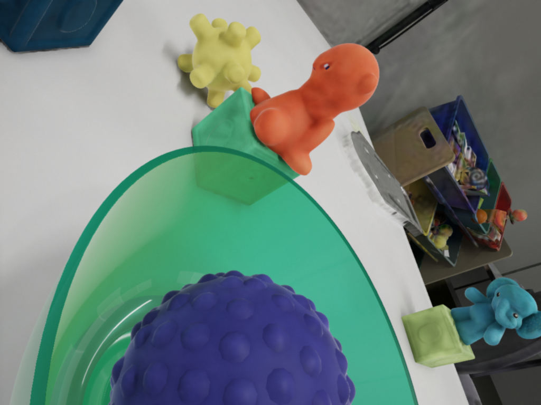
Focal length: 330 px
In this photo, of the gray plate at <364, 158> and the blue elephant toy at <478, 316>, the one closer to the camera is the blue elephant toy.
Between the light green cube at <433, 349> and point <177, 141>, the one that lies farther from the camera is the light green cube at <433, 349>.
For point <287, 109> versus the yellow spiky toy at <215, 44>, closer to the camera is point <287, 109>.
The depth of the orange toy at <303, 124> is 20.9 centimeters.
